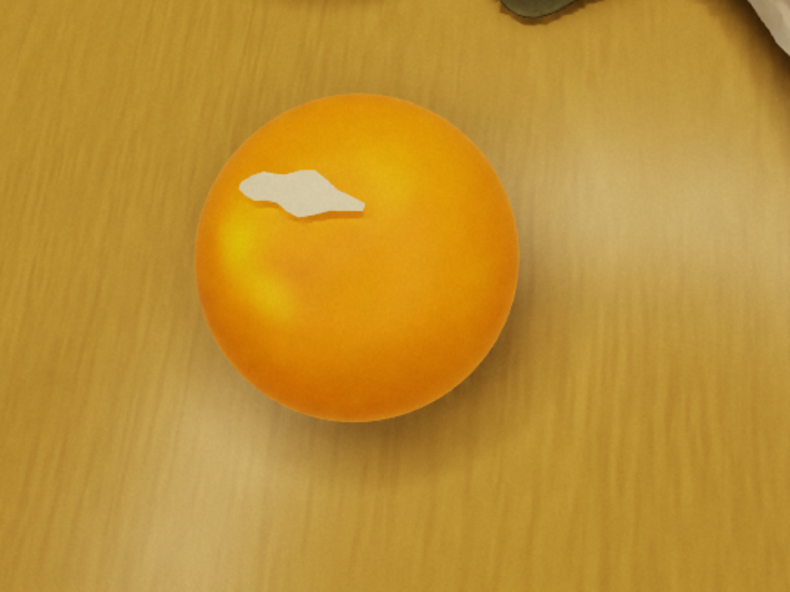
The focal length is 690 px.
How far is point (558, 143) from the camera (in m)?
0.197
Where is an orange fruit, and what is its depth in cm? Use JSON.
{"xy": [358, 297], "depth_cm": 13.0}
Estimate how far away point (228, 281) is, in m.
0.136
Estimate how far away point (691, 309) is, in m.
0.181
